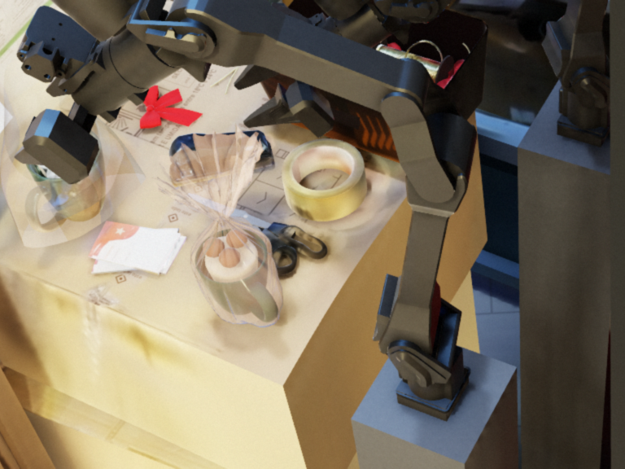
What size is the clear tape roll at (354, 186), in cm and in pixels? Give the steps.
True span: about 10.3 cm
Edge pixels: (284, 186), (365, 173)
Span in pixels = sqrt((365 - 284)^2 + (186 - 173)^2) = 82 px
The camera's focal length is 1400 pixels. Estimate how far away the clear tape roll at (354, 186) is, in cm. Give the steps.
Depth = focal length * true span / span in pixels = 1400 * 10.3 / 82 = 175.9 cm
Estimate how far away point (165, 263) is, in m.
1.722
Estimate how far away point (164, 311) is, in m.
1.681
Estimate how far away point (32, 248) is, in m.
1.767
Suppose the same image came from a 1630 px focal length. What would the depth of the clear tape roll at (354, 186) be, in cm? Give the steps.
Depth = focal length * true span / span in pixels = 1630 * 10.3 / 82 = 204.7 cm
